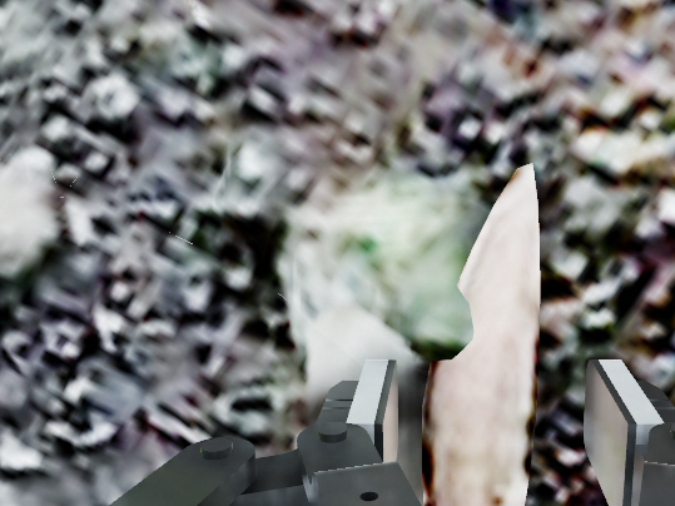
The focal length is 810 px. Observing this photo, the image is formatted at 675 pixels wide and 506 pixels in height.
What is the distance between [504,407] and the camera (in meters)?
0.18

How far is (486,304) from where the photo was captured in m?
0.17

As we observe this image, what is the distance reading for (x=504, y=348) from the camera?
17.5cm

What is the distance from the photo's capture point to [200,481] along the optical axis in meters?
0.12

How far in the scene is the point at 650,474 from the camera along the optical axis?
0.11m

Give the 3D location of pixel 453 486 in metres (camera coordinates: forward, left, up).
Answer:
(0.180, -0.027, -0.053)

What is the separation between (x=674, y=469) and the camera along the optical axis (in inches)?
4.23

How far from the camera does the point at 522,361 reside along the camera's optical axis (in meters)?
0.18

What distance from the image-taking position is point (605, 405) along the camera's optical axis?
15.4 cm

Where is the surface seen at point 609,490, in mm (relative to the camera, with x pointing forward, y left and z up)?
(150, -53, -46)

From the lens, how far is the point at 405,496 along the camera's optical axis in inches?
4.13

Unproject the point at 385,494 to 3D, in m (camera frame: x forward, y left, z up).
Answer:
(0.106, -0.006, -0.032)
